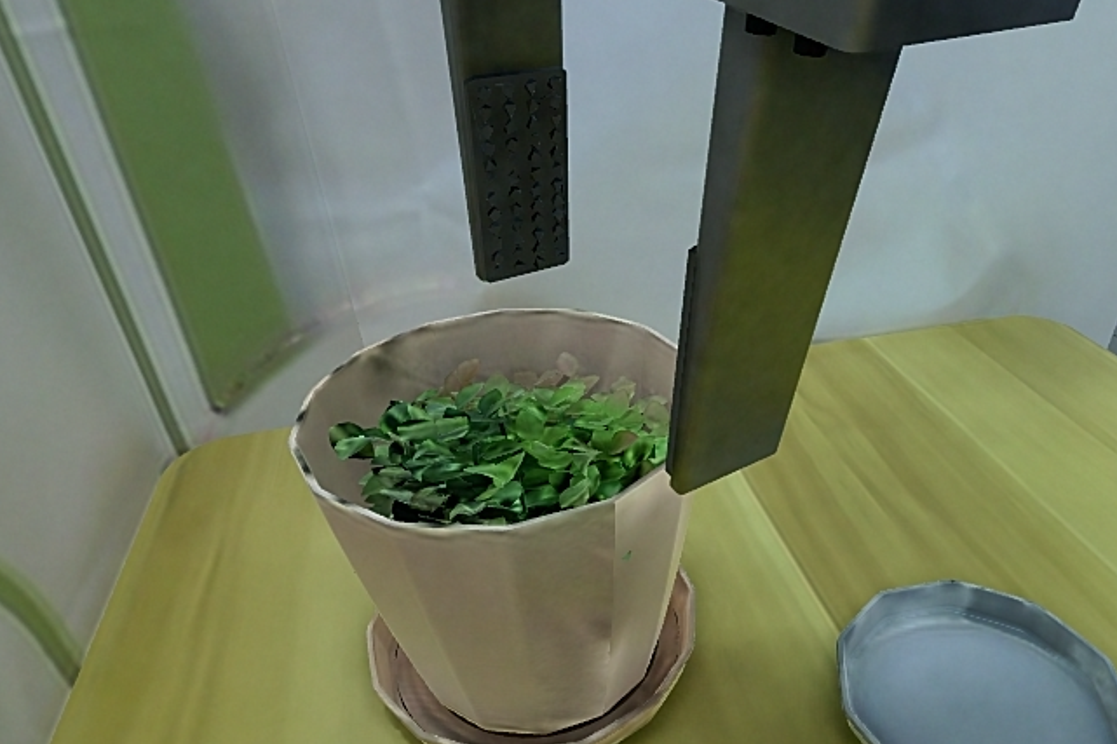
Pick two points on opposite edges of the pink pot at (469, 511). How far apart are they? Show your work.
Actual size: about 16.9 cm
Edges: (472, 313), (523, 738)
Size in the image = sqrt((523 - 472)^2 + (738 - 313)^2) = 428 px
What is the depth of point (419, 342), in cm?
30.0
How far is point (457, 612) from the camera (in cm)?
22.7
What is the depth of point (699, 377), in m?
0.125
